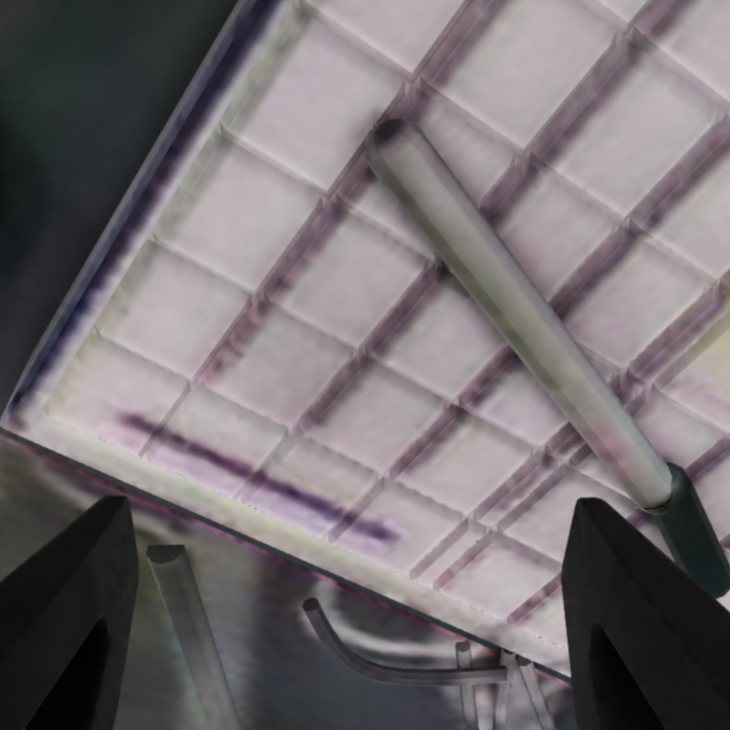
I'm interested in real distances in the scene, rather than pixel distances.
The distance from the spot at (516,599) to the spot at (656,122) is ten centimetres.
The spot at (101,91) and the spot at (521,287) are seven centimetres apart.
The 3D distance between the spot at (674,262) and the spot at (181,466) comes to nine centimetres.
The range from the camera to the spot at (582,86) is twelve centimetres.
